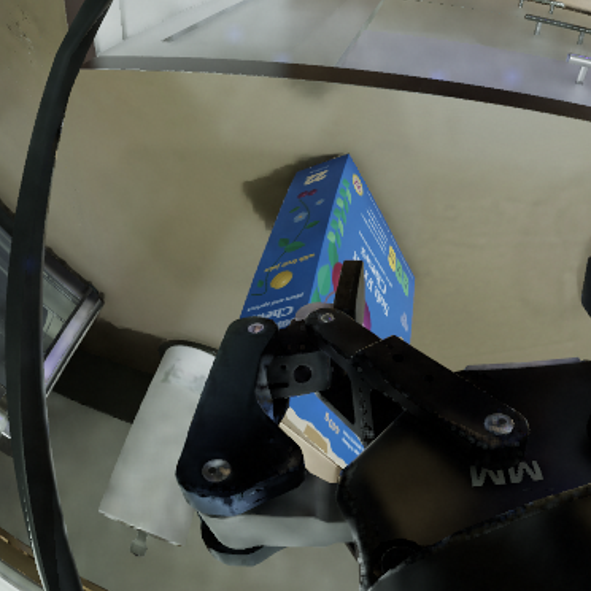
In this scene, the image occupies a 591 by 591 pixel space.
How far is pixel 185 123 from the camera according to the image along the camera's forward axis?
0.390 meters

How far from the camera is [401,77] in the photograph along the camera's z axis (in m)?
0.329

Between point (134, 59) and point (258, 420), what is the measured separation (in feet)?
1.392

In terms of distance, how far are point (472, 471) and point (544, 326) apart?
494mm

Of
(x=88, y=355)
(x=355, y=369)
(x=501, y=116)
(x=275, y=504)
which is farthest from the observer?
(x=88, y=355)

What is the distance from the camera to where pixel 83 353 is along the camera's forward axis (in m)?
0.892

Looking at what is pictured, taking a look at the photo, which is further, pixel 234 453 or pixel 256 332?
pixel 256 332

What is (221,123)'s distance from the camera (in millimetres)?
379

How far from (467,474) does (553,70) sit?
0.491 meters

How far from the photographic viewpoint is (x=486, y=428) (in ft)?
0.226

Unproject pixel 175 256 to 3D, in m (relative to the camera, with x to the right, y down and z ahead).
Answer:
(-0.155, -0.044, 0.546)

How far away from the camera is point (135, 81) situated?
0.370 meters

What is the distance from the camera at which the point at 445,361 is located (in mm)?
575

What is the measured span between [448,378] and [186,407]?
1.936ft

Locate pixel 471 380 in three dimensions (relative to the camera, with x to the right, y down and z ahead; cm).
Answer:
(3.8, 2.0, 9.1)

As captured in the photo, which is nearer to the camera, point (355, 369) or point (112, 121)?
point (355, 369)

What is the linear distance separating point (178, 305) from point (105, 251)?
131mm

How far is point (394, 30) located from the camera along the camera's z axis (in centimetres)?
46.8

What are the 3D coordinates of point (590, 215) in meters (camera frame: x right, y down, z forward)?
(0.283, -0.068, 0.343)

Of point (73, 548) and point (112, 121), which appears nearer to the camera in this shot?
point (112, 121)

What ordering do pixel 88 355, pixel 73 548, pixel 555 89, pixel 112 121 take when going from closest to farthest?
pixel 555 89 < pixel 112 121 < pixel 73 548 < pixel 88 355

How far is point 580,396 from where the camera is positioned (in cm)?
7.8

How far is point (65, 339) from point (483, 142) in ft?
2.032
